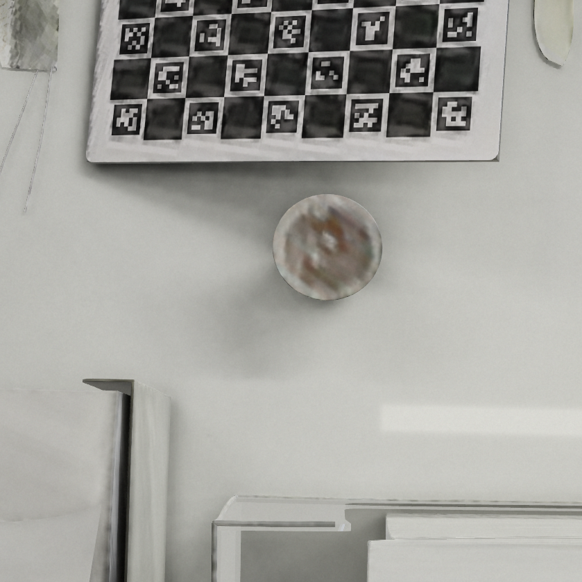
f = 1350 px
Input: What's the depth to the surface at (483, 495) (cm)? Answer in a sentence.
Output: The surface at (483, 495) appears at a camera distance of 63.1 centimetres.
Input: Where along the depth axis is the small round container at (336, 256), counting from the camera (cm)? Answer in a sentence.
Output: The distance from the camera to the small round container at (336, 256) is 60.1 centimetres.
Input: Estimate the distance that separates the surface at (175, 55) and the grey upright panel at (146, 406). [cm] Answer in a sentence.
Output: As the crow flies, the surface at (175, 55) to the grey upright panel at (146, 406) is 17.6 centimetres.
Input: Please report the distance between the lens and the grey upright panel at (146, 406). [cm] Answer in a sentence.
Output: The distance between the lens and the grey upright panel at (146, 406) is 56.6 centimetres.
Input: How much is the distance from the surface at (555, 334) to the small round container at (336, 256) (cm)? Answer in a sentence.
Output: Between the surface at (555, 334) and the small round container at (336, 256), the distance is 11.7 centimetres.
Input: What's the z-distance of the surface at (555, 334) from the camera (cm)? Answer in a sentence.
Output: The image puts the surface at (555, 334) at a depth of 63.9 centimetres.
